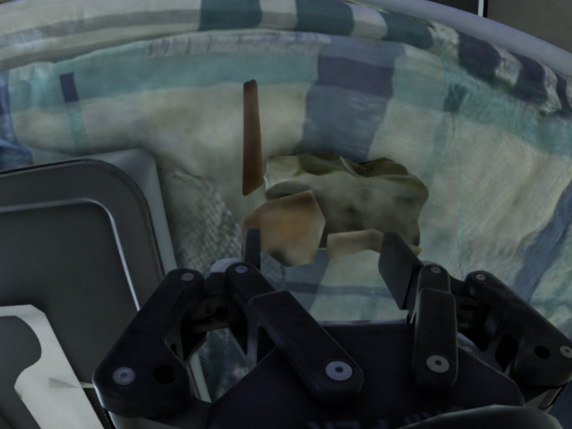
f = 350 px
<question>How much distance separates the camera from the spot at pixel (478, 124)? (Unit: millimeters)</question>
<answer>270 mm</answer>
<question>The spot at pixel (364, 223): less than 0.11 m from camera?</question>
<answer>No</answer>
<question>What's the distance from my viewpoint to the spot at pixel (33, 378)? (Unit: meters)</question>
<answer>0.210 m</answer>
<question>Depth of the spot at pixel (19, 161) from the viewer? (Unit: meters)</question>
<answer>0.248 m</answer>
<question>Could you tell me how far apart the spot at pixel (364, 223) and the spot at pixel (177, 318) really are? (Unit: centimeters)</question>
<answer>15.6 cm</answer>
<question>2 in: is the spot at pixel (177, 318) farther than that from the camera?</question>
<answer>Yes</answer>
